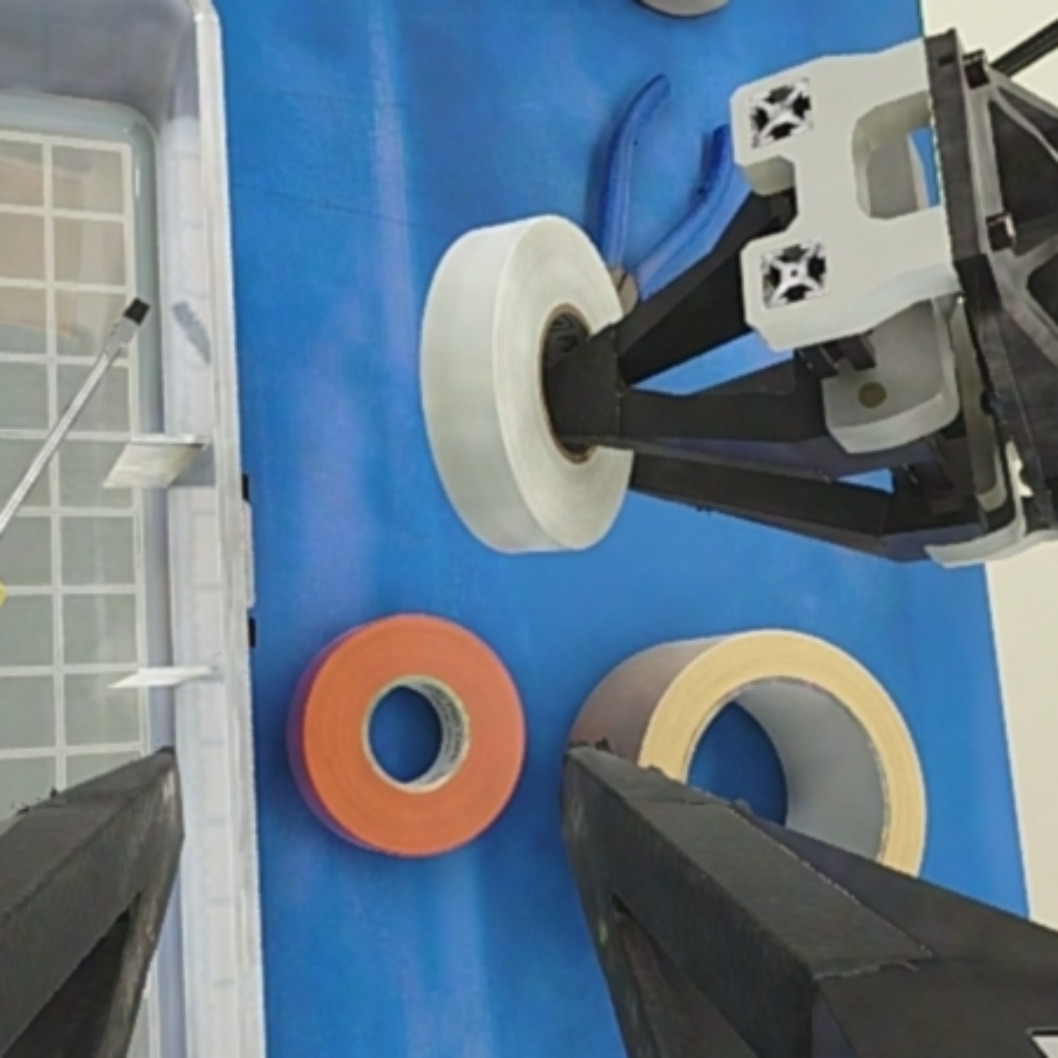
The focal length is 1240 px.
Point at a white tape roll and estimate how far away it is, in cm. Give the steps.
Position in the image: (498, 489)
Edges: (510, 222), (537, 550)
Size in the image = √((537 - 510)² + (550 - 222)²) = 329 px
Real size ≈ 6.9 cm
Distance = focal length × real size / size in the image = 1240 × 6.9 / 329 = 26.0 cm
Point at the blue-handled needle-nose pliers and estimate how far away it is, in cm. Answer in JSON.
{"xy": [676, 238], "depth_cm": 45.9}
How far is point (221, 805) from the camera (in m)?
0.315
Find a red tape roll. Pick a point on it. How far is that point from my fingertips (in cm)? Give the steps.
Where the fingertips would meet: at (374, 771), depth ≈ 16.2 cm
Red tape roll: at (395, 812), depth ≈ 37.7 cm
Ahead = object depth - fingertip depth = 37.7 - 16.2 = 21.5 cm
Right of the fingertips ≈ 0.3 cm
Down from the fingertips ≈ 4.9 cm
Distance = √(ahead² + right² + down²) = √(21.5² + 0.3² + 4.9²) = 22.1 cm
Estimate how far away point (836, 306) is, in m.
0.190
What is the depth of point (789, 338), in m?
0.200
